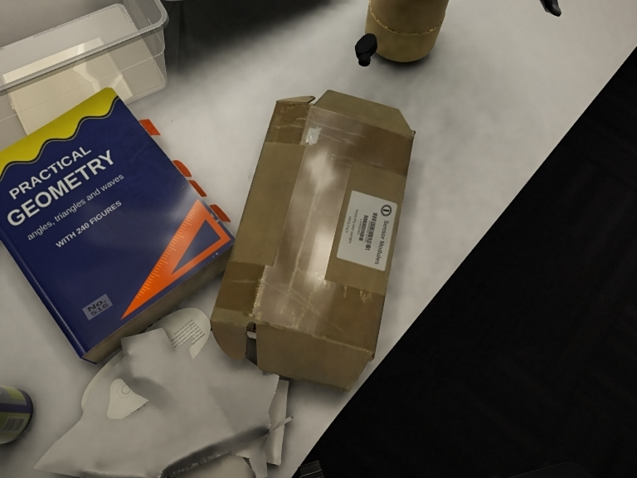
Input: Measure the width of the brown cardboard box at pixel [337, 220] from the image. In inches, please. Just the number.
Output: 6.2
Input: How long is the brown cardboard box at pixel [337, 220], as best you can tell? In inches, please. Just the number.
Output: 12.2
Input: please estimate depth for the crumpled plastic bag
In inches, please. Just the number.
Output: 18.4
